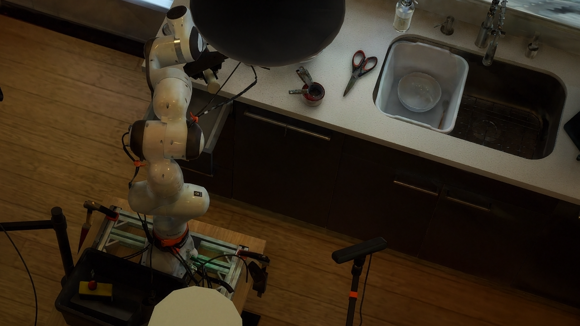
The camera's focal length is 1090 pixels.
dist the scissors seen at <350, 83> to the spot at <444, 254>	0.9 m
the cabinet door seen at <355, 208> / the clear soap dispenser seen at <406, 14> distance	0.8 m
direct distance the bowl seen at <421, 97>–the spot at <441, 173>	0.4 m
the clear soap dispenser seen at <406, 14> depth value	4.0 m
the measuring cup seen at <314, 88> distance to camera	3.9 m
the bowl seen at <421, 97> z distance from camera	4.2 m
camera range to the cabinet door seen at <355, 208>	4.4 m
